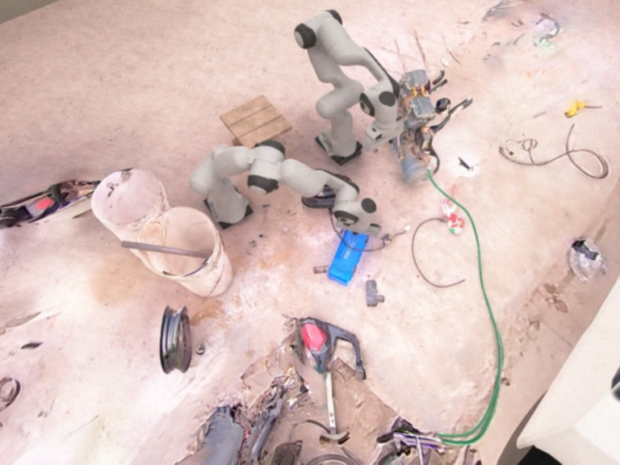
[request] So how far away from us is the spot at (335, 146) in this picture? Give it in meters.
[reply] 2.32m
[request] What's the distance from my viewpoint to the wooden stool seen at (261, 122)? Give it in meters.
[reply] 2.27m
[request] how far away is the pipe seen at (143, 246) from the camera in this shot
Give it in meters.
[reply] 1.77m
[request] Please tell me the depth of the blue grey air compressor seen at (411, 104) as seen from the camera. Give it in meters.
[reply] 2.02m
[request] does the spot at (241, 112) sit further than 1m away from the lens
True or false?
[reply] True
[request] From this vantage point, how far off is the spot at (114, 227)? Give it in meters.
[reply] 1.87m
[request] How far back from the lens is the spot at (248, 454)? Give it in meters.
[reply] 1.90m
